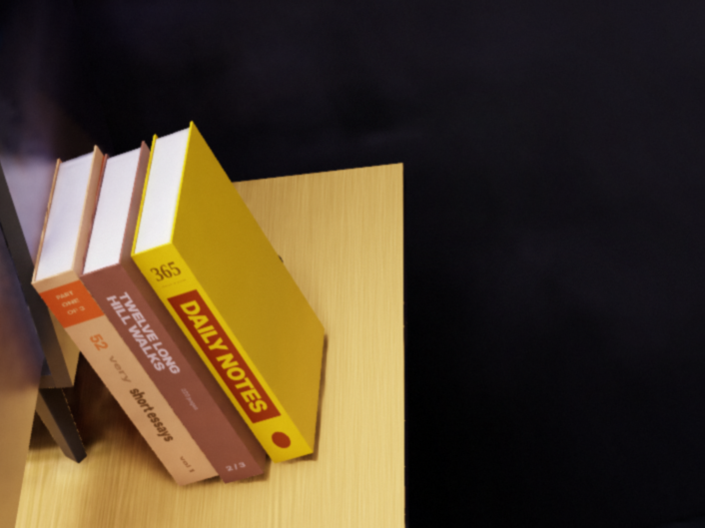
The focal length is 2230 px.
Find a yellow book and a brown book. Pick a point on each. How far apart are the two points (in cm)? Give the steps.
Yellow book: pixel (197, 250), depth ~ 183.6 cm
Brown book: pixel (228, 429), depth ~ 190.3 cm
Offset across the image ~ 15.4 cm
Depth offset = 190.3 - 183.6 = 6.7 cm
Straight-line distance = sqrt(offset across the image**2 + depth offset**2) = sqrt(15.4**2 + 6.7**2) = 16.8 cm
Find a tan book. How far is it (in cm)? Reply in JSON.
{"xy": [155, 423], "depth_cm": 190.7}
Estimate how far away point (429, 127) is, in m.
2.36
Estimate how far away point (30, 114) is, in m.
1.85
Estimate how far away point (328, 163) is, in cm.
238.5
